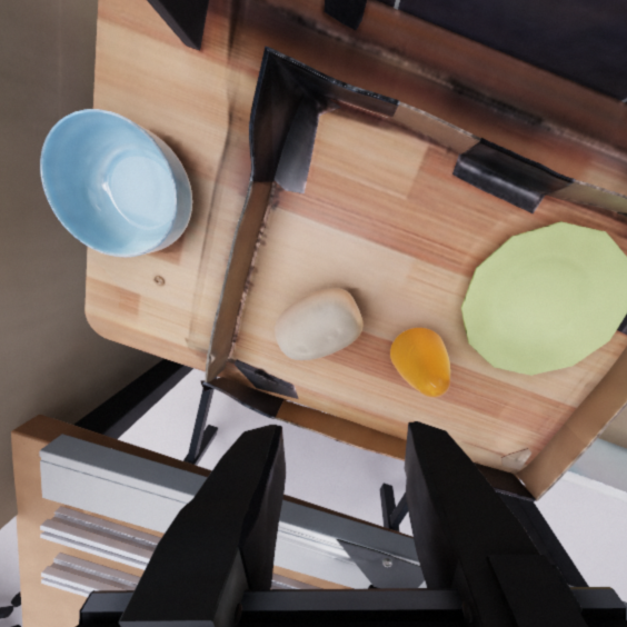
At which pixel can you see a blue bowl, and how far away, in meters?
[143,183], 0.173 meters

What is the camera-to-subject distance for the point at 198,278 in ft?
0.632

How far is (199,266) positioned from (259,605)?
0.176m

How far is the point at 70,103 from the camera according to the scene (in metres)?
0.232

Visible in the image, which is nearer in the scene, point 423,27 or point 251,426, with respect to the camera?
point 423,27

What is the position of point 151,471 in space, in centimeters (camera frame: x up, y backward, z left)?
(-14.2, -25.4, 14.3)

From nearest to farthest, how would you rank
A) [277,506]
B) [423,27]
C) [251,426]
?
[277,506] → [423,27] → [251,426]

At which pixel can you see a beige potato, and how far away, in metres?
[296,331], 0.154 metres

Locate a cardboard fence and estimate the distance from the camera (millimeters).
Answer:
(272, 112), 142 millimeters

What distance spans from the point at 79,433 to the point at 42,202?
220 millimetres

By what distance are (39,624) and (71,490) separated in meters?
0.324

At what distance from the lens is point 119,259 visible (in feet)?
0.643

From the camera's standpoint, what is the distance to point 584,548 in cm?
89.5

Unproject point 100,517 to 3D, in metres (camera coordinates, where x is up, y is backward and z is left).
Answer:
(-0.214, -0.301, 0.221)

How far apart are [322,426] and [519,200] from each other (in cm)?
19.3

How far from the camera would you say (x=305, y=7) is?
137mm

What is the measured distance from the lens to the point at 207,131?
16.2cm

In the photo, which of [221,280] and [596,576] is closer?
[221,280]

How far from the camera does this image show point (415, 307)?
0.178 meters

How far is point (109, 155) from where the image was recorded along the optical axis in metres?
0.168

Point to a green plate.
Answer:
(521, 300)
